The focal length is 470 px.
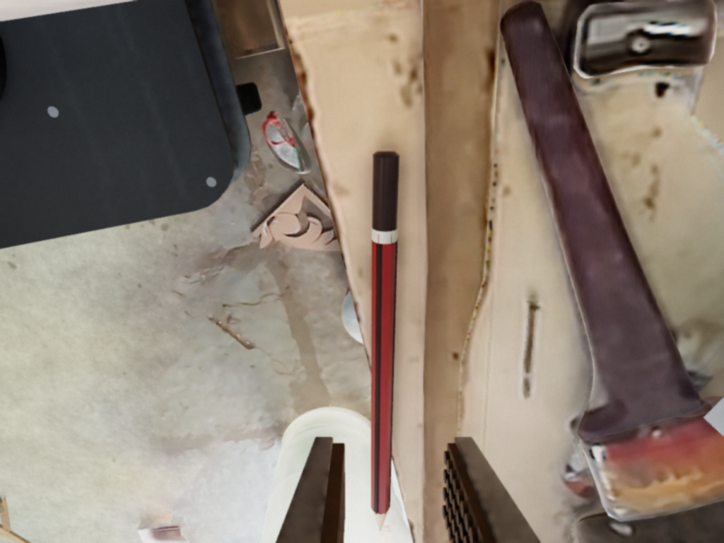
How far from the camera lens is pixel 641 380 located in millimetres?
151

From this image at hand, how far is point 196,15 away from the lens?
0.58 metres

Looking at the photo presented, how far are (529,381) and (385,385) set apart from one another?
0.05m

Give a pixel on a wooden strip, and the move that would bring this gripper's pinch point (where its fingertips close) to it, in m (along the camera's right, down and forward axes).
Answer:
(462, 83), offset (0.019, -0.103, 0.009)

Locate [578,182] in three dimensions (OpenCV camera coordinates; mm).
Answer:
(60, -25, 130)

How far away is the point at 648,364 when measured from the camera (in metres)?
0.15

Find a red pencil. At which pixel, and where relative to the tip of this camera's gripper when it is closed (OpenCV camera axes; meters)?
(379,505), offset (-0.001, 0.043, 0.076)

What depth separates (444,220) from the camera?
0.470 feet

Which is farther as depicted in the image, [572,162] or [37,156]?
[37,156]

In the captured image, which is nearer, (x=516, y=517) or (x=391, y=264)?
(x=516, y=517)

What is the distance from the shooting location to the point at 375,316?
15.4 cm

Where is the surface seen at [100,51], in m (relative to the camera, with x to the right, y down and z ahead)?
(-0.286, -0.241, 0.515)

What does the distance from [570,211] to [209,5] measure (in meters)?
0.60

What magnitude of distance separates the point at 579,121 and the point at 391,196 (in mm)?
54

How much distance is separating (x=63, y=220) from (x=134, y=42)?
0.24 m

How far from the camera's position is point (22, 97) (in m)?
0.54

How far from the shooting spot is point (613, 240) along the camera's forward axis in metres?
0.14

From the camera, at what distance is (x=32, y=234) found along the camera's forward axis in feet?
1.99

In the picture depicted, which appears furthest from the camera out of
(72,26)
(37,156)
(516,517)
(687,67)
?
(37,156)

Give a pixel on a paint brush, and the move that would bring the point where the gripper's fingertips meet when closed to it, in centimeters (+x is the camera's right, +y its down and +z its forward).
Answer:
[669, 494], offset (9.8, 2.4, 4.4)
